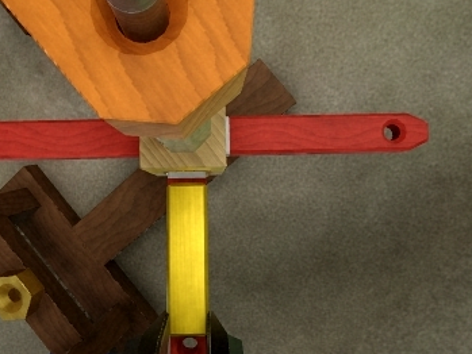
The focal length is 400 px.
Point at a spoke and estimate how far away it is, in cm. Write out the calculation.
Pixel: (252, 134)
Edges: (326, 114), (327, 153)
Size in pixels = sqrt((327 - 326)**2 + (153 - 114)**2) = 39 px
True size ~ 1.8 cm
Depth = focal length * true size / size in pixels = 400 * 1.8 / 39 = 18.5 cm
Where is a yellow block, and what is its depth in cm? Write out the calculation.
Pixel: (184, 323)
Edges: (187, 182), (187, 336)
Size in pixels = 336 - 182 = 154 px
True size ~ 6.5 cm
Depth = focal length * true size / size in pixels = 400 * 6.5 / 154 = 16.9 cm
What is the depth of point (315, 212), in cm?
26.9
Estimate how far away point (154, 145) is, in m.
0.156
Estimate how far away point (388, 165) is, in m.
0.256
